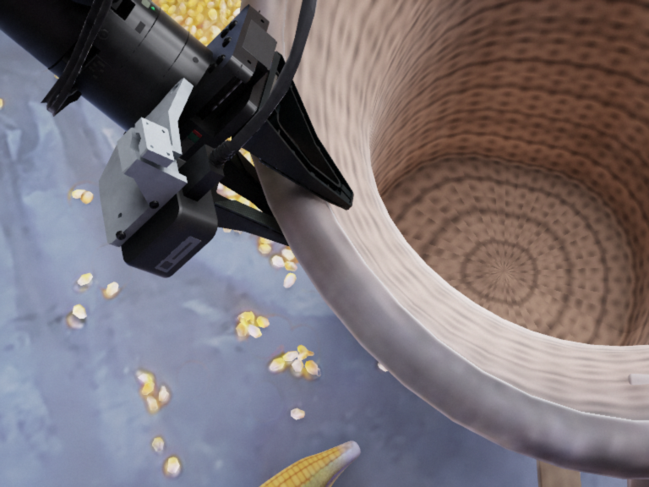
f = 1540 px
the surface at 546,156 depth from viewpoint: 129 cm
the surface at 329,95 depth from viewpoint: 88 cm
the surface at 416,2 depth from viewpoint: 101 cm
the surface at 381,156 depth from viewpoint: 121 cm
